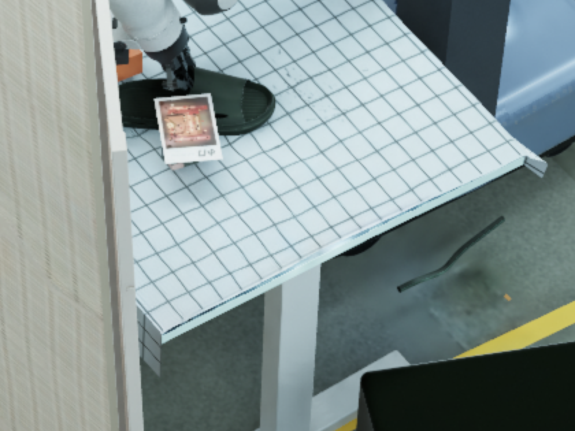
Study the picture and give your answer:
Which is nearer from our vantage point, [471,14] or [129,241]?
[129,241]

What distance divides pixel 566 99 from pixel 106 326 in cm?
132.7

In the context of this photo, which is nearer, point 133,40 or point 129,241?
point 129,241

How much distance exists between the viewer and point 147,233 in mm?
4213

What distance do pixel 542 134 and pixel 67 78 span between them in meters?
1.573

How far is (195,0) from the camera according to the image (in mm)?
4092

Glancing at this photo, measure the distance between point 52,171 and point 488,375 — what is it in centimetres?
87.6

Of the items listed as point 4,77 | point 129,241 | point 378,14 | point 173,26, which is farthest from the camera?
point 378,14

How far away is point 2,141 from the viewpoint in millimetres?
4056

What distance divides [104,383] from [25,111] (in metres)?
0.543

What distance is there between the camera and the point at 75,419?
4439 millimetres

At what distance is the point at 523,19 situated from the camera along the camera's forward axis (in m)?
5.155

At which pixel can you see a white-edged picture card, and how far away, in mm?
(195, 133), 4237 mm

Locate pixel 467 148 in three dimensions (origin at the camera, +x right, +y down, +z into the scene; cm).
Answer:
(29.0, -10.8, 435.0)

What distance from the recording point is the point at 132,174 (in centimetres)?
429.2

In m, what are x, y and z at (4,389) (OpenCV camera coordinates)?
(-0.482, 0.297, 4.599)

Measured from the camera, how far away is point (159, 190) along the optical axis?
4.272 m

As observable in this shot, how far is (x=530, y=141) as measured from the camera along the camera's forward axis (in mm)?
5117
